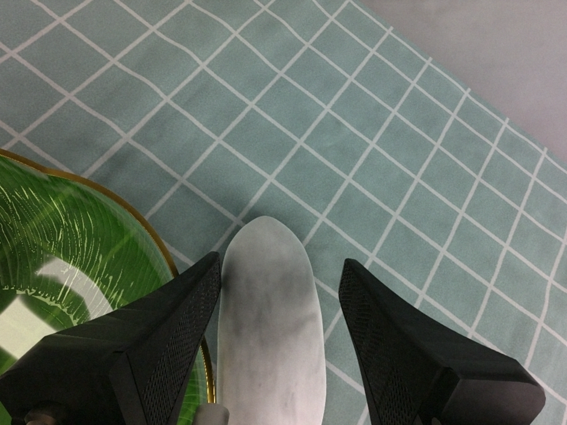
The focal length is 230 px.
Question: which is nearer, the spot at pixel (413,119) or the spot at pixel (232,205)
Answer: The spot at pixel (232,205).

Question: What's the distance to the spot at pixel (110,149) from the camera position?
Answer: 15.2 cm.

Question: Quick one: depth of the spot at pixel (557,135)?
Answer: 21.8 cm.

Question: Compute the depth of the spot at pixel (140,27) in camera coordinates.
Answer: 17.3 cm.

